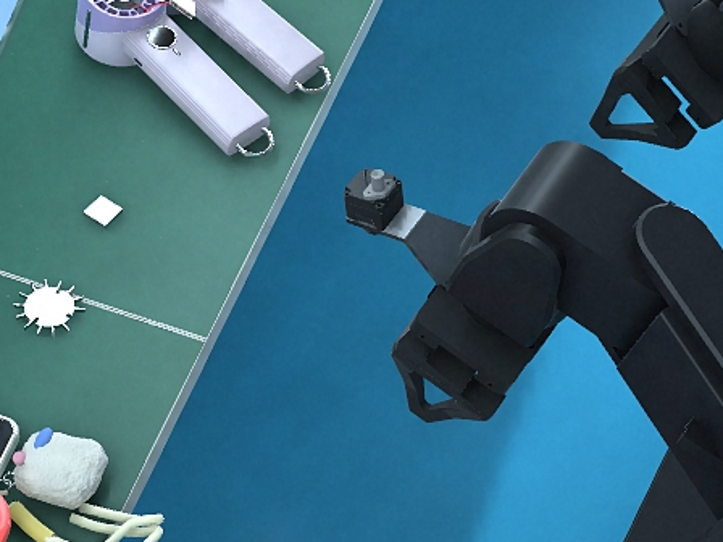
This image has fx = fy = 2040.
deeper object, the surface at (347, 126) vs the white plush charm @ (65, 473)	surface at (347, 126)
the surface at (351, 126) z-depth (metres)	2.4
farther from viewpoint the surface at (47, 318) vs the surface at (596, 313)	surface at (47, 318)
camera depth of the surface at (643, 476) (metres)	2.2
